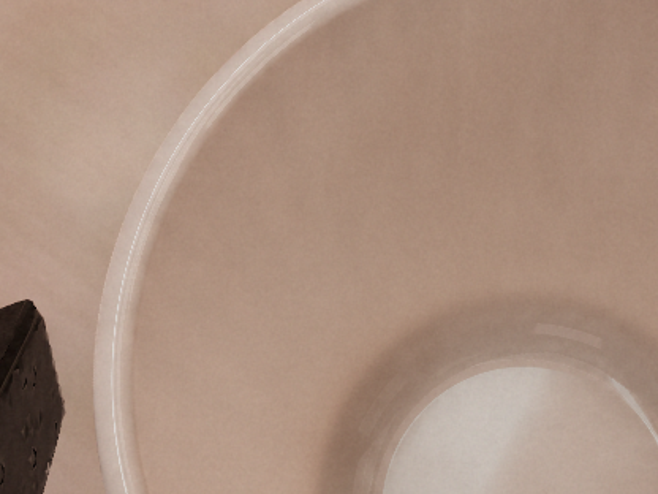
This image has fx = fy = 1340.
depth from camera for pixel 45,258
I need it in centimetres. The depth is 21.6cm.
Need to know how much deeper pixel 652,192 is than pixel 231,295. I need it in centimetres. Roughly 2.1cm farther from the camera.
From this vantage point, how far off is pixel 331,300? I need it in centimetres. The camera is 15.9cm from pixel 331,300.
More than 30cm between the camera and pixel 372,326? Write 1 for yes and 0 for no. 0
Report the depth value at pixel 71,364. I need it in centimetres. Maybe 21.0cm.
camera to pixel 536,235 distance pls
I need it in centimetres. Around 17.0cm.
